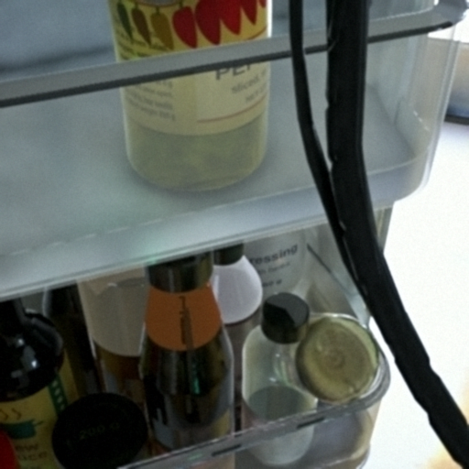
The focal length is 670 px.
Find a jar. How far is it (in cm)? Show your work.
Location: (348, 343)
Opposite edges: (321, 401), (353, 317)
Apparent size = √((353 - 321)² + (401 - 317)²) = 90 px
Real size ≈ 5.9 cm
Distance = focal length · real size / apparent size = 670 · 5.9 / 90 = 43.9 cm
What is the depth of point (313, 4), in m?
0.441
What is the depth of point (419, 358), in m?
0.185
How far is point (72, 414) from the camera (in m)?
0.450
